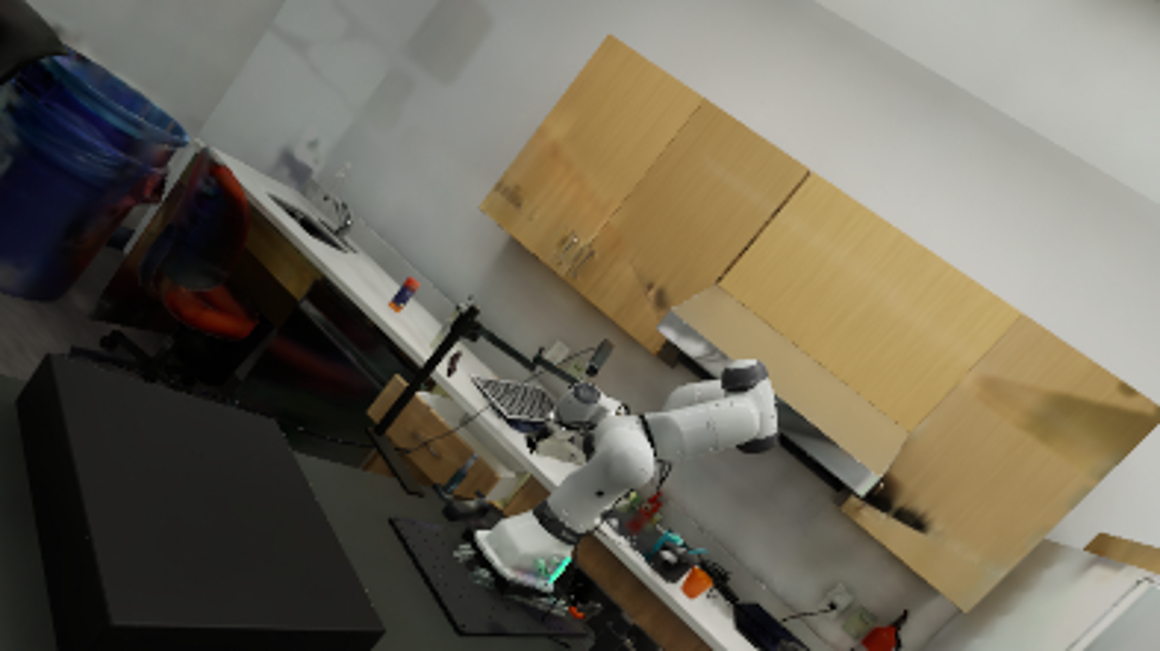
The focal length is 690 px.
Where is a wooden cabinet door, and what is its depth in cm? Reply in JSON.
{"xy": [708, 166], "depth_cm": 232.2}
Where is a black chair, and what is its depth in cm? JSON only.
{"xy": [19, 51], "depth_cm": 209.3}
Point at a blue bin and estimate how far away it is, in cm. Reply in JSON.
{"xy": [63, 166], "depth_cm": 244.1}
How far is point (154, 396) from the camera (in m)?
1.025
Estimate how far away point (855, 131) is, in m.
2.513
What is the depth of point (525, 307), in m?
2.886
